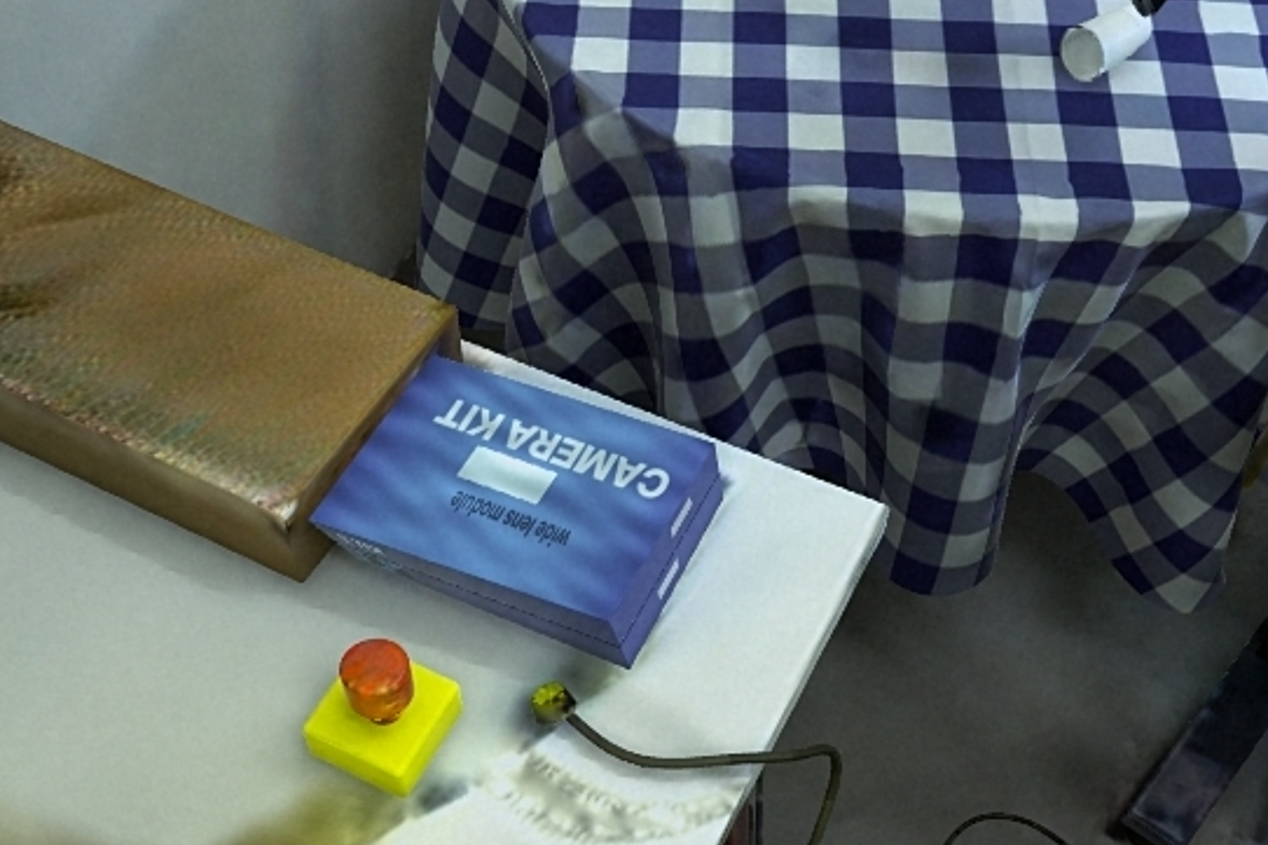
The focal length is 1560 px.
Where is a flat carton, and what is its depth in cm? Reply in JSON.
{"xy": [185, 385], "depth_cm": 98.3}
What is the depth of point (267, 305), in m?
1.02
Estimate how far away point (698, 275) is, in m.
1.28
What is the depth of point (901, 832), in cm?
172.7
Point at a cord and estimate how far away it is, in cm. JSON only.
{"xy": [625, 754], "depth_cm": 92.0}
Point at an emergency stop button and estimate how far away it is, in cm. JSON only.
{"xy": [375, 722], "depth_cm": 90.6}
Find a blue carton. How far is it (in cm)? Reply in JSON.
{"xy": [492, 481], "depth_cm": 96.2}
